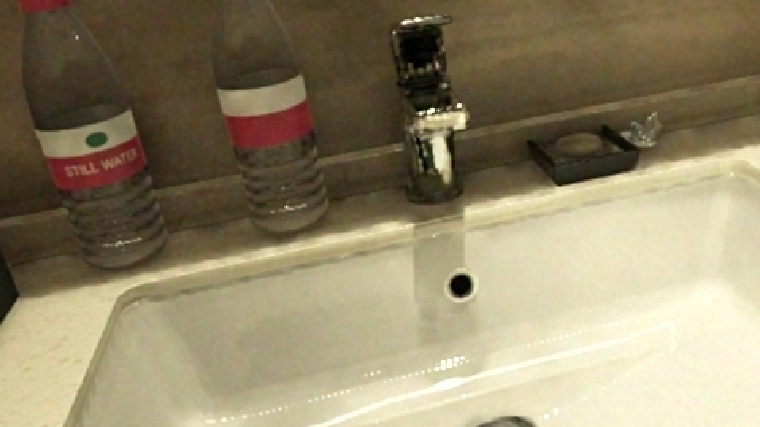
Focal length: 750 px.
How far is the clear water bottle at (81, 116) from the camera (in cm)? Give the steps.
Actual size ≈ 19.3 cm
Opposite edges: (46, 9), (132, 267)
Size in the image = √((132 - 46)² + (267 - 9)²) = 272 px
Depth = focal length × actual size / size in the image = 750 × 19.3 / 272 = 53.2 cm
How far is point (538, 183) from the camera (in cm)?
63.8
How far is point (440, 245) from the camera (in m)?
0.604
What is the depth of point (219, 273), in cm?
56.4
